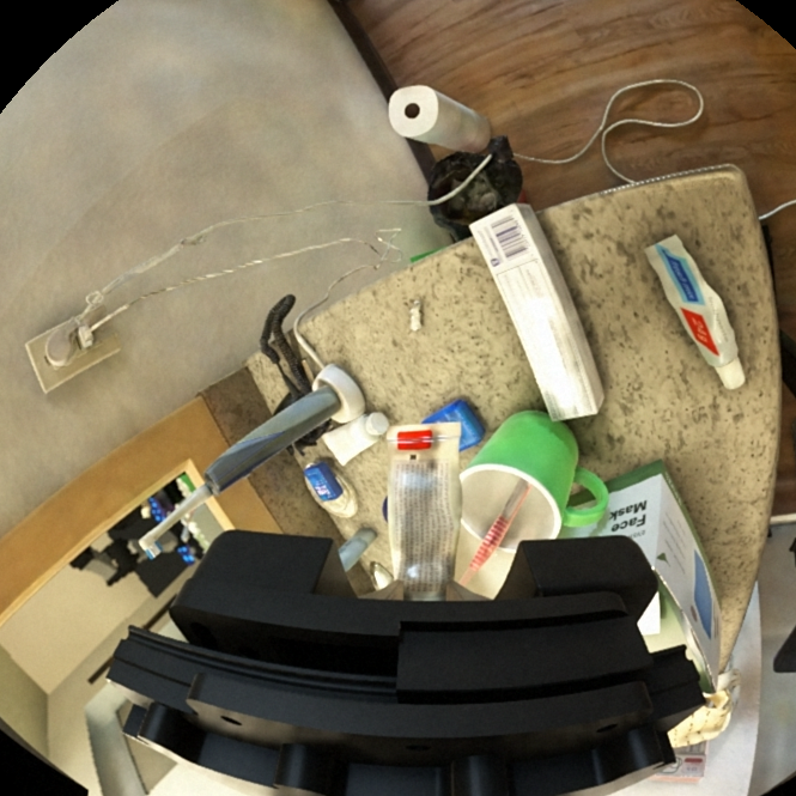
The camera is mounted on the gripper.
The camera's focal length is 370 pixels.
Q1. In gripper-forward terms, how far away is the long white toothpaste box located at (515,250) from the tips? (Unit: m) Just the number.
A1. 0.123

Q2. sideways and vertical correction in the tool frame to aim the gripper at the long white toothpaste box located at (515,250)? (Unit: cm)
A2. right 5.4, then up 13.6

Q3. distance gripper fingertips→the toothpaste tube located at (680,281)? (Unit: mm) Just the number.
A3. 215

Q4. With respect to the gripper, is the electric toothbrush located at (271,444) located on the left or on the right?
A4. left

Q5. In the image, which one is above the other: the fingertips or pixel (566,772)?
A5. the fingertips

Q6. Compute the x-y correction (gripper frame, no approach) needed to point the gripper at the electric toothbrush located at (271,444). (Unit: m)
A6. left 0.131, then down 0.012

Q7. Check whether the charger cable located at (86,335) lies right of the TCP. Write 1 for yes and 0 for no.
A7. 0

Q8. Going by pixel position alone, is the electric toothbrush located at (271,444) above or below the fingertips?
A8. above

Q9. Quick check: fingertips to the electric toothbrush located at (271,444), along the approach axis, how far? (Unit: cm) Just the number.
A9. 15.0

